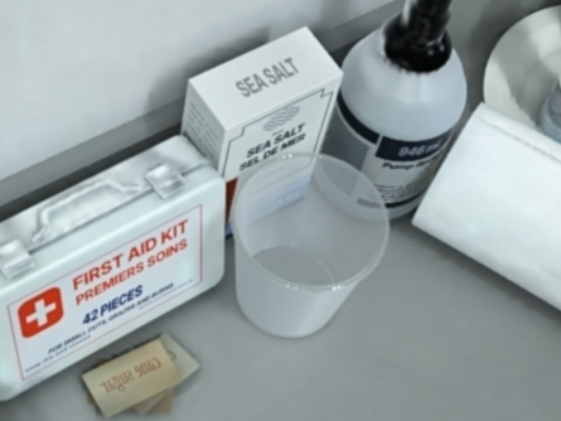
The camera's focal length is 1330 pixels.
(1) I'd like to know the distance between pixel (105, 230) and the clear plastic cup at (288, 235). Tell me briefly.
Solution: The estimated distance from the clear plastic cup at (288, 235) to pixel (105, 230) is 7.7 inches.
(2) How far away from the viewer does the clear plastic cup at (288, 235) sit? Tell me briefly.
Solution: From the viewpoint of this photo, the clear plastic cup at (288, 235) is 41.0 inches away.
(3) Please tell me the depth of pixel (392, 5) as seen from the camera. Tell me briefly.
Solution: Measured from the camera, pixel (392, 5) is 42.1 inches away.
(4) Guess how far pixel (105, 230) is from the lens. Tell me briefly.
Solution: Along the camera's viewing axis, pixel (105, 230) is 35.0 inches out.
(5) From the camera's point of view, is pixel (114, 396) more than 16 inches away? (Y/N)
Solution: Y
